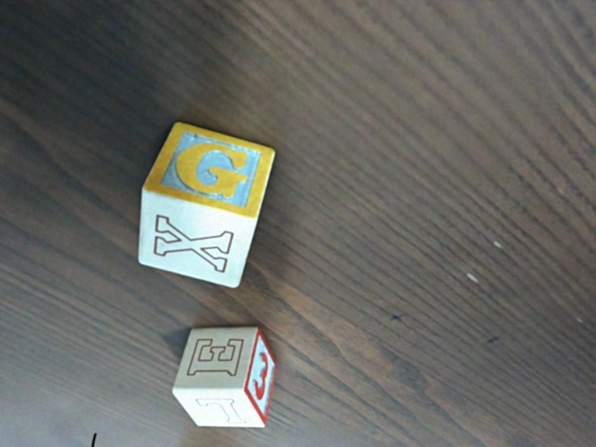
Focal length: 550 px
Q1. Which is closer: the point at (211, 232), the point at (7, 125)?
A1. point at (211, 232)

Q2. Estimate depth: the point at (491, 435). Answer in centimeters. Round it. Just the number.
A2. 26

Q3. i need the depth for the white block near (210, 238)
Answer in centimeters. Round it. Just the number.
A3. 14

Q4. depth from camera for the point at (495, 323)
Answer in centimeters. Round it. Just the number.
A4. 20

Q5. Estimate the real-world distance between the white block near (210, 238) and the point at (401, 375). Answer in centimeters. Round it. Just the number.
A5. 13

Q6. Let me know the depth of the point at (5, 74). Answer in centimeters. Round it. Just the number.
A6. 15

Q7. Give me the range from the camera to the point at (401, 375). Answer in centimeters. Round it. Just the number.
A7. 24

